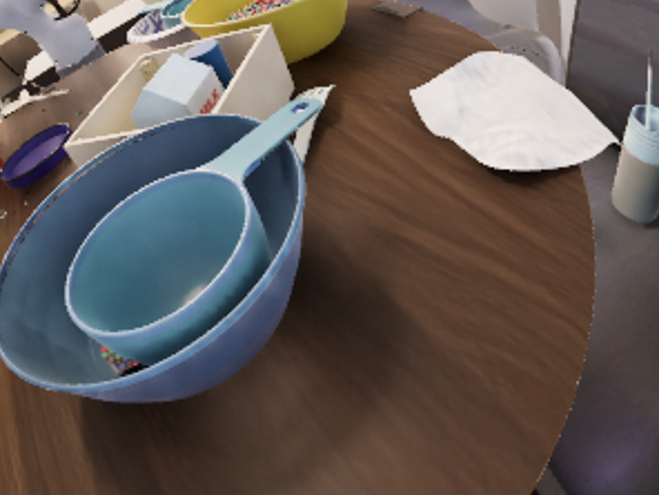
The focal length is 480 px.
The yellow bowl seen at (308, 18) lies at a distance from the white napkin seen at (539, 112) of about 20.7 cm.
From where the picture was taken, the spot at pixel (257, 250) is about 18.1 cm away.
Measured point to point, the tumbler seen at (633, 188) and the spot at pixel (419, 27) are 81.8 cm apart.
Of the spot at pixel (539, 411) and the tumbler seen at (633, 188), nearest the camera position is the spot at pixel (539, 411).
